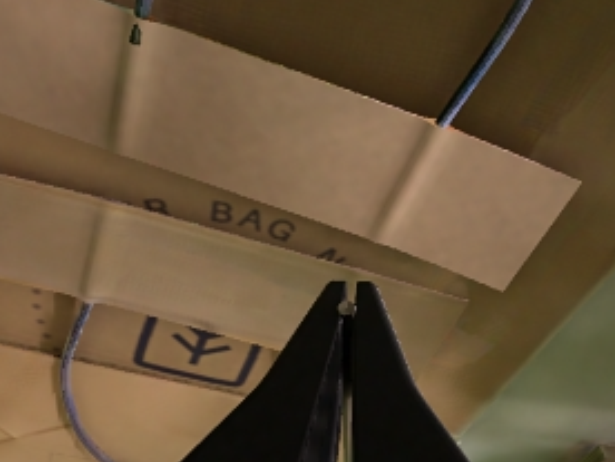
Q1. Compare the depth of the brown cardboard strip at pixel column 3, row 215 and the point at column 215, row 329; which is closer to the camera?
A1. The brown cardboard strip at pixel column 3, row 215.

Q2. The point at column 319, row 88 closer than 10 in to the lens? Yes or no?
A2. Yes.

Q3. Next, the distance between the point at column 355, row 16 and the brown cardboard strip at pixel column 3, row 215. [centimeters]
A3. 12 cm.

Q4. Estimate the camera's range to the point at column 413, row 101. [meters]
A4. 0.15 m.

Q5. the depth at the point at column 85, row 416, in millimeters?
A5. 266 mm.

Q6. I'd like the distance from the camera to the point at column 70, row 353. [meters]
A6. 0.23 m.

